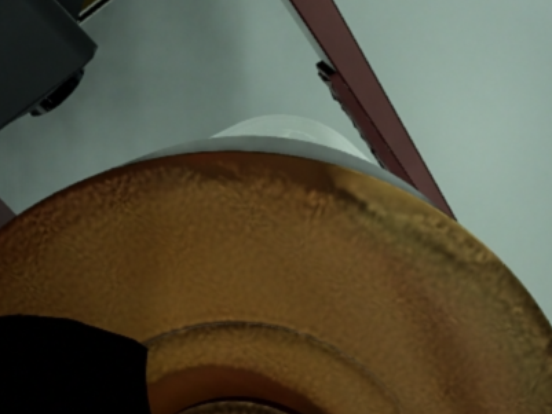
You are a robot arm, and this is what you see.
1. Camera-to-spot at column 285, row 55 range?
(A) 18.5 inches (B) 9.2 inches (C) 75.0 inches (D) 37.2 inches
(B)
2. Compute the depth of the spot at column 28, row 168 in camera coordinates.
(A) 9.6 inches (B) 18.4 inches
(A)
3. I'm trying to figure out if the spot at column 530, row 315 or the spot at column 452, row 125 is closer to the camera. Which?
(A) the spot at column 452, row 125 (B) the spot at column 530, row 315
(B)
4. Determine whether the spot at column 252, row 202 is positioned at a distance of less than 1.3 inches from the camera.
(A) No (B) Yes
(A)
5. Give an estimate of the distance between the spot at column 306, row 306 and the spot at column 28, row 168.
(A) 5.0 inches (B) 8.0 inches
(B)
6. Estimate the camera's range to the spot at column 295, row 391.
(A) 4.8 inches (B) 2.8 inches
(B)
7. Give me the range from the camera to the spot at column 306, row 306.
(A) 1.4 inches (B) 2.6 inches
(B)
